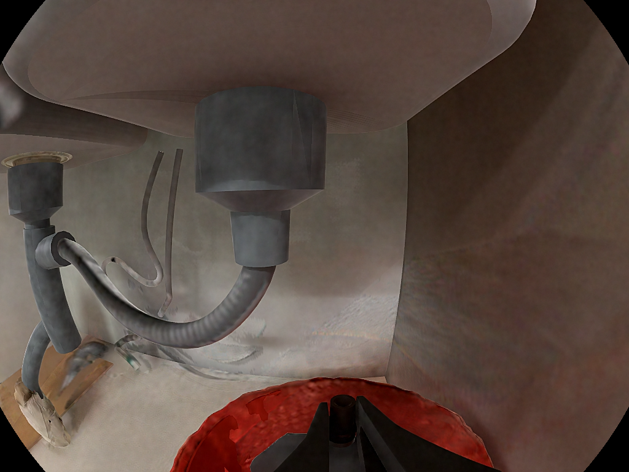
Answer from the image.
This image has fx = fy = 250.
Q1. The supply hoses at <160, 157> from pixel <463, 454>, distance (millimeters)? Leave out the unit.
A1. 577

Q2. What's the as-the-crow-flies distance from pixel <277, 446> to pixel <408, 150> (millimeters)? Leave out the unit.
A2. 469

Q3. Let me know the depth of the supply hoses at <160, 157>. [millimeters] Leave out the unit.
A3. 348

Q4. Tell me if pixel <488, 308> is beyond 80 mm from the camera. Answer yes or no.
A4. yes

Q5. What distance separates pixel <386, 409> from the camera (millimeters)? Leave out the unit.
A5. 237

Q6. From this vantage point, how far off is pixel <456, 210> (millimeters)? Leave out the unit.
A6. 268

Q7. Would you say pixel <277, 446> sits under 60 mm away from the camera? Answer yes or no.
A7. no

